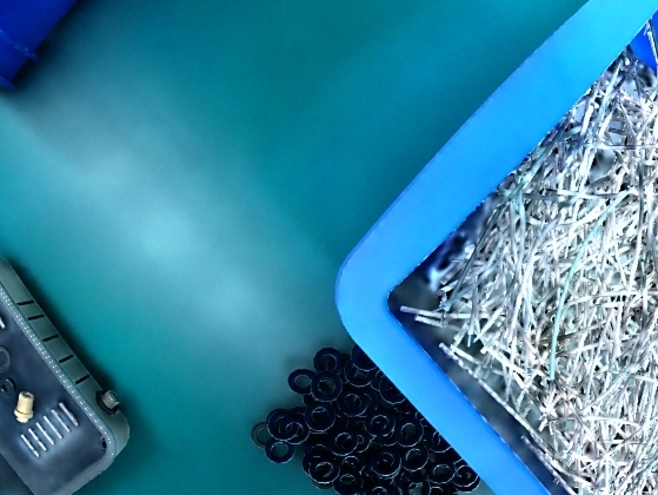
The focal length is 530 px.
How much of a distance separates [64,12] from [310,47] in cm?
10.7

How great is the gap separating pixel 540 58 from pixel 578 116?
65 mm

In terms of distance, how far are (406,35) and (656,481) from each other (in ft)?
0.667

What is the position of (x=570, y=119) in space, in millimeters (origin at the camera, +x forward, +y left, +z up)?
(149, -75, 38)

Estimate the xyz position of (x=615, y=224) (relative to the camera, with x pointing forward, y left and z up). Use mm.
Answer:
(164, -99, 7)

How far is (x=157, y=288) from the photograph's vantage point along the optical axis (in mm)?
195

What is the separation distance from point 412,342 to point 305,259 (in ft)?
0.252

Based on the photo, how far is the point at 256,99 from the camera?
7.72 inches

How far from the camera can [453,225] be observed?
0.425 ft

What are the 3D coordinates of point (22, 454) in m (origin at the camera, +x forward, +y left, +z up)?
(0.184, 0.125, -0.089)

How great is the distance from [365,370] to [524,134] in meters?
0.103

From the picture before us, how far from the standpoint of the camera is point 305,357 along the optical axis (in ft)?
0.648

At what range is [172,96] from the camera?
194 millimetres

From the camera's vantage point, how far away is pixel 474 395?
183 millimetres

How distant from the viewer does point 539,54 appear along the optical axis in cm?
13.0

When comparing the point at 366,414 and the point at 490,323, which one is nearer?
the point at 490,323

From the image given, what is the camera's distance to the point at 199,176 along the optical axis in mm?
195

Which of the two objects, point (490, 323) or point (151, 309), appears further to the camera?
point (151, 309)

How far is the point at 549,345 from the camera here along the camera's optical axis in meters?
0.171

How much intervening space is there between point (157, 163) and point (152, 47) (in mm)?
48
